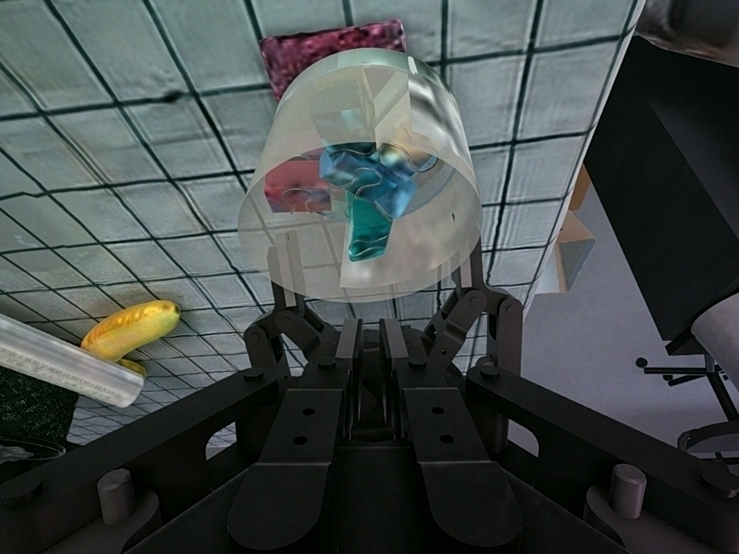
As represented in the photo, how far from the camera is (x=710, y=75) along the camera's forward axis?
1.499 feet

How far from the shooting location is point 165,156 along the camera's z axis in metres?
0.224

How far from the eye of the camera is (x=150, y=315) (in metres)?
0.328

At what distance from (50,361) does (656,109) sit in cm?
61.3

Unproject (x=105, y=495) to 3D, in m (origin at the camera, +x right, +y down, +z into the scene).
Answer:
(-0.044, 0.036, 0.070)

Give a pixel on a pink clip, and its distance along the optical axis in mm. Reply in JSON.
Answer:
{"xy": [300, 192], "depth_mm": 179}

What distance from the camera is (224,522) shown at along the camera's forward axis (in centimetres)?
6.3

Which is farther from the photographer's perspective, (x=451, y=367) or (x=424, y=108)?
(x=451, y=367)

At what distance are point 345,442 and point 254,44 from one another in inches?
6.58

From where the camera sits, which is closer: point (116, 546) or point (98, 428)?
point (116, 546)

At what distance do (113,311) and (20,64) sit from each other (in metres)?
0.230

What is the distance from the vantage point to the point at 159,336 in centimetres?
34.4

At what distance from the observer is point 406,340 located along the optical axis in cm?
14.2

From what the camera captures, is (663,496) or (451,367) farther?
(451,367)

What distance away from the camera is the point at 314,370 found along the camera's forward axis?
11.0 centimetres

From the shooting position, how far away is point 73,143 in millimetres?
217

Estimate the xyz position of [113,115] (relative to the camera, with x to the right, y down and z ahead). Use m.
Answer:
(-0.125, -0.079, 0.204)

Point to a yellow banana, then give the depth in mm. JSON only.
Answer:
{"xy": [147, 324], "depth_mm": 330}

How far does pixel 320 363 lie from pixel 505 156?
0.171 meters
